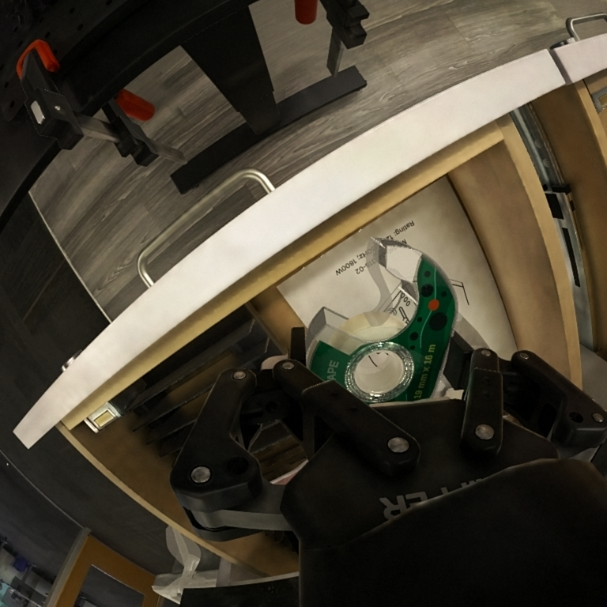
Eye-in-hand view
depth at the drawer at (269, 232) (cm) ... 10.6
pixel (488, 111) z-depth (cm) ... 8.9
measured depth of pixel (35, 122) (cm) ... 10.1
closest between pixel (292, 367) and pixel (534, 245) ... pixel (292, 367)
estimated 3D distance, pixel (112, 63) to the drawer at (269, 232) (cm) ... 17.1
foreground pick, pixel (252, 461) vs pixel (194, 206) ... pixel (252, 461)
pixel (112, 63) range from camera (cm) ... 12.8
